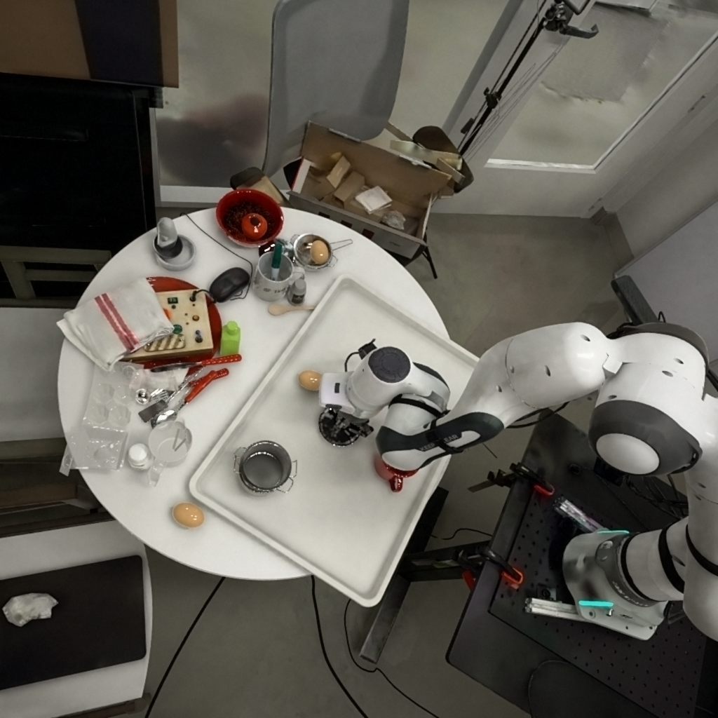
A string stretched from the red bowl at x=259, y=200 to the clear plastic packaging at x=90, y=441 would measure 70 cm.
Relative to the camera, the white red striped towel at x=113, y=313 sits at a depth of 115 cm.
From where the picture was taken, point x=26, y=500 is about 115 cm away.
The distance from the camera to point x=660, y=292 is 246 cm.
From the viewpoint of this photo, the red bowl at x=259, y=200 is 140 cm away.
A string stretched from point x=660, y=292 to the white red striped towel at x=113, y=313 would measure 228 cm.
Point x=486, y=702 lies at roughly 180 cm from the camera.
Looking through the camera, the clear plastic packaging at x=90, y=441 is about 108 cm away.
